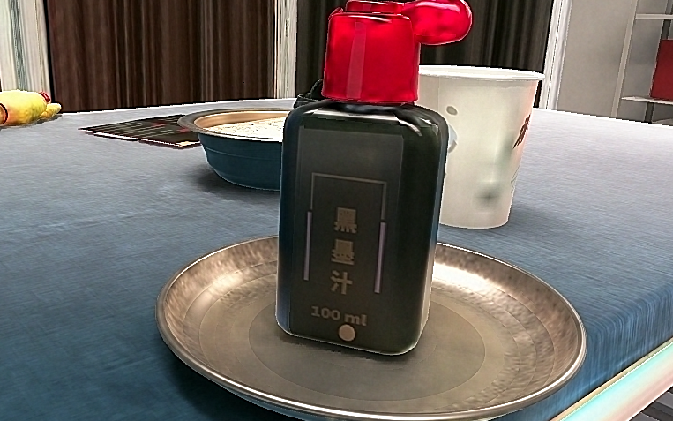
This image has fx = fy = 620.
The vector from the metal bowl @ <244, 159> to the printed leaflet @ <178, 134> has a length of 19.9 cm.
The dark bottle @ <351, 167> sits 17.9 cm from the camera.
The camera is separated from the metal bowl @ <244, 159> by 37.1 cm.
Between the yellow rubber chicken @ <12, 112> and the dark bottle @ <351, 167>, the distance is 48.4 cm.
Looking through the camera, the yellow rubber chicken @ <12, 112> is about 55.5 cm away.
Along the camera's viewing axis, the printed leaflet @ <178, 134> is 54.7 cm out.
